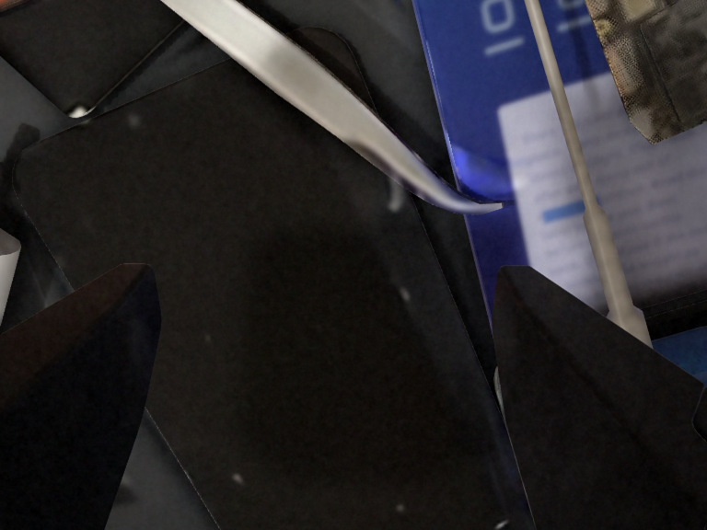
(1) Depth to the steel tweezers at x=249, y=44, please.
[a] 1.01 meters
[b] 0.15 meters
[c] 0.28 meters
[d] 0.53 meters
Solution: b
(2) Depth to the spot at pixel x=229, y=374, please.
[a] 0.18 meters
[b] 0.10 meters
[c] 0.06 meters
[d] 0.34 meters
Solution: a
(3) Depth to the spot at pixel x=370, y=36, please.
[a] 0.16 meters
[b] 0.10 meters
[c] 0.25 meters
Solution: a
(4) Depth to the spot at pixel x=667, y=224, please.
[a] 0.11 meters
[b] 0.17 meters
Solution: b
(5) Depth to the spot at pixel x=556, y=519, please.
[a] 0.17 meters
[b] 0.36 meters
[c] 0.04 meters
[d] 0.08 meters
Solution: d
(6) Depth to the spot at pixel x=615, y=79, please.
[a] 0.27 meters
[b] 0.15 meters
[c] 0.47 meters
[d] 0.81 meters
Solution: b
